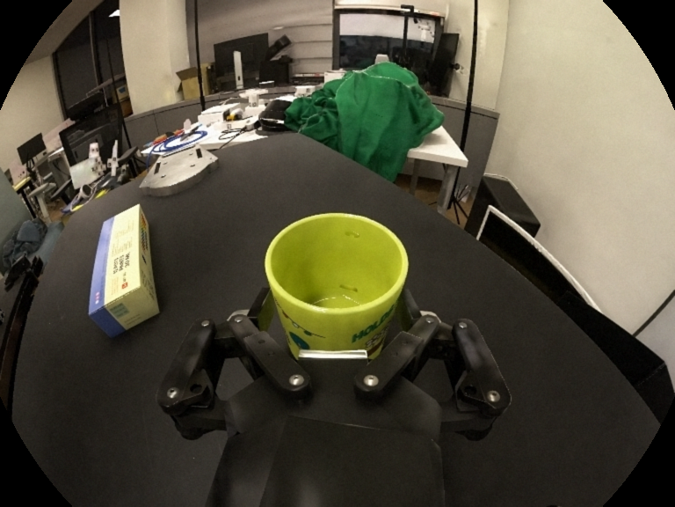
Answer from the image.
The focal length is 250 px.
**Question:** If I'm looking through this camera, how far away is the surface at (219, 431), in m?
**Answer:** 0.143 metres

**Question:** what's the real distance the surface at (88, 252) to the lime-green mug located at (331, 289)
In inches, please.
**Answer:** 17.0 inches

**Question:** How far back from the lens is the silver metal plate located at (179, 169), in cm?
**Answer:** 45.1 centimetres

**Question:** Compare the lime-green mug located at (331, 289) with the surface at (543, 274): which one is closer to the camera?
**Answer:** the lime-green mug located at (331, 289)

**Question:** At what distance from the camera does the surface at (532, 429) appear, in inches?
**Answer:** 5.2 inches

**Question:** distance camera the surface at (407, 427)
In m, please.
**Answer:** 0.070 metres

